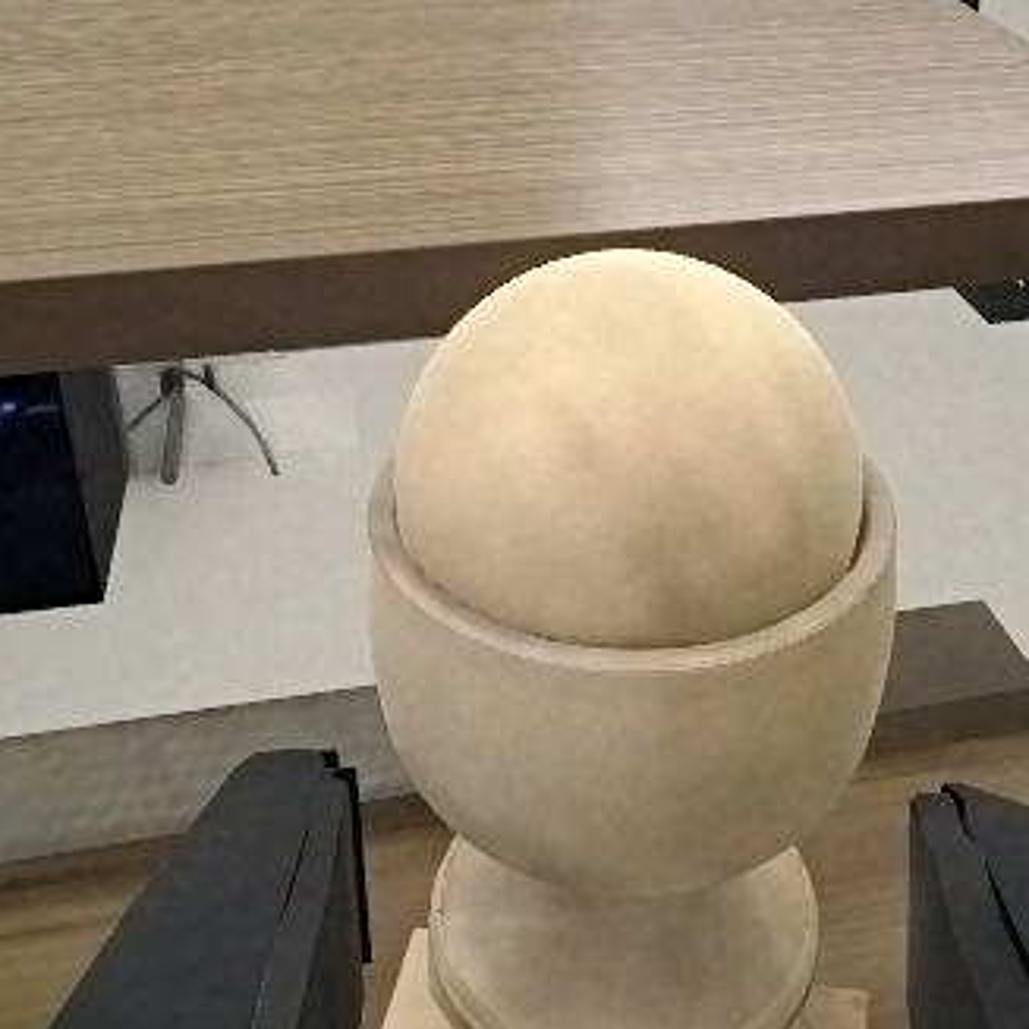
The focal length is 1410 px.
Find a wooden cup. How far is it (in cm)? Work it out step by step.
Location: (652, 857)
Opposite edges: (409, 776), (852, 773)
Apparent span = √((852 - 409)² + (776 - 773)²) = 443 px
Real span ≈ 3.9 cm
Depth = focal length × real span / apparent span = 1410 × 3.9 / 443 = 12.4 cm
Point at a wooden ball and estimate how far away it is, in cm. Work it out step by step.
Location: (706, 426)
Opposite edges: (397, 449), (858, 449)
Apparent span = 858 - 397 = 461 px
Real span ≈ 3.8 cm
Depth = focal length × real span / apparent span = 1410 × 3.8 / 461 = 11.6 cm
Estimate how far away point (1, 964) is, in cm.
25.4
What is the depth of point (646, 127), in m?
0.25
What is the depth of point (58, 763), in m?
0.30
